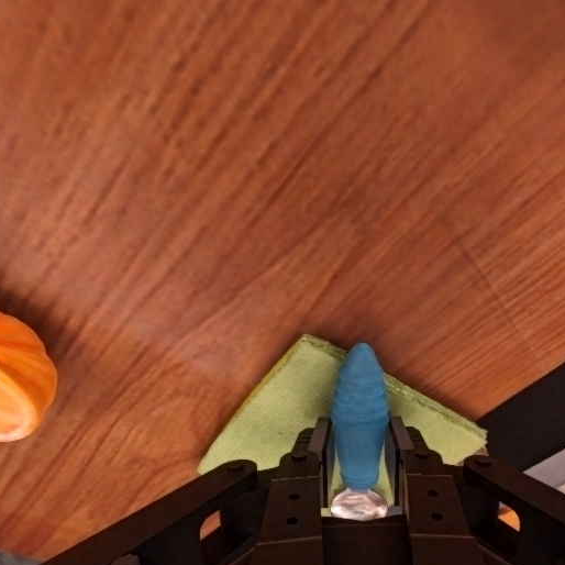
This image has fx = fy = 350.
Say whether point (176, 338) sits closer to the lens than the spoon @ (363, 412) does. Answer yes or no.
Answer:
No
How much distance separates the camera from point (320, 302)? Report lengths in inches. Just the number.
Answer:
5.5
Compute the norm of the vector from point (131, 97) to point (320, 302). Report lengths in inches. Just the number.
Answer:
3.0
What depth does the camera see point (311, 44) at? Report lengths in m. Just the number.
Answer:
0.112
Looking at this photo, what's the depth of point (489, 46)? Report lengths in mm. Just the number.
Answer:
103
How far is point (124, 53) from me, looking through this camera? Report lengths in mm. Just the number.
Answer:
122
